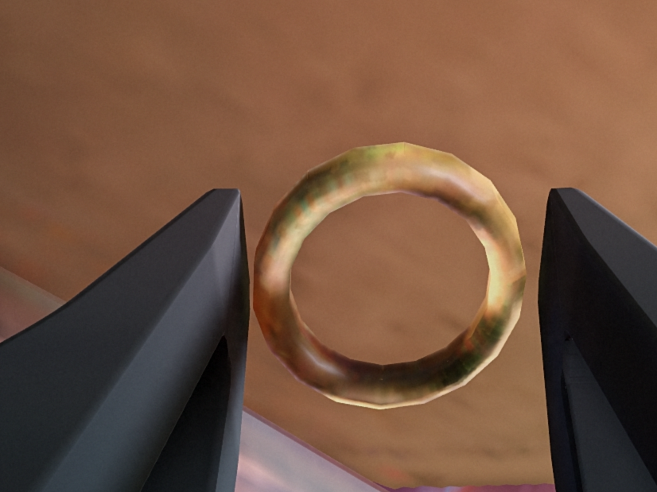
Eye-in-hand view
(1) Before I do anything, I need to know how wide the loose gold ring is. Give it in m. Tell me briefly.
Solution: Something like 0.03m.
